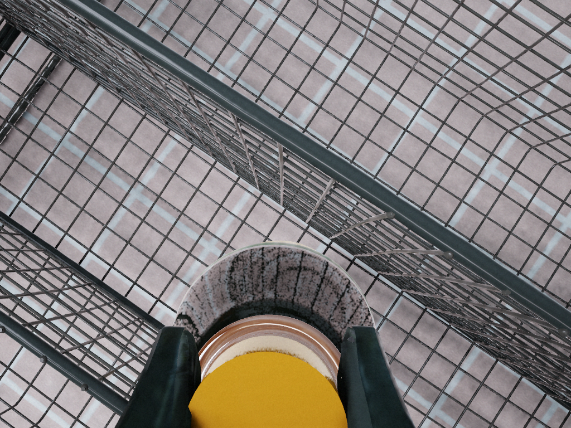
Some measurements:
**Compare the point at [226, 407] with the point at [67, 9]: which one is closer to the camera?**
The point at [226, 407] is closest.

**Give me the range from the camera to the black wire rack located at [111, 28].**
The depth is 0.11 m.

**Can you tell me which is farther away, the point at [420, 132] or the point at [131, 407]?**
The point at [420, 132], by depth.

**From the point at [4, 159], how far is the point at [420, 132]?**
Around 0.22 m, point to point.

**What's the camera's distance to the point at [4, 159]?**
The camera is 0.31 m from the point at [4, 159].

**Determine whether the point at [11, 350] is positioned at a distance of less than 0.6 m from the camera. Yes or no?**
Yes.

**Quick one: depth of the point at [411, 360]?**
That's 0.30 m.

